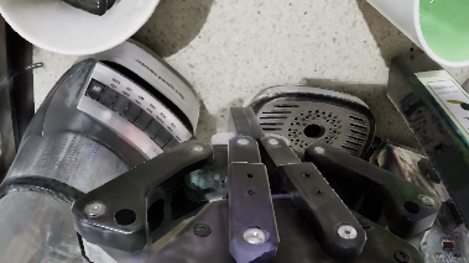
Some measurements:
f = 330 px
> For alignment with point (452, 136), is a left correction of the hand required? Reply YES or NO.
NO
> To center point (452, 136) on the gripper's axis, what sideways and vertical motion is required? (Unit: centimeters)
18.7 cm to the right and 2.4 cm down
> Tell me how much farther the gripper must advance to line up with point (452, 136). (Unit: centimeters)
2.0 cm
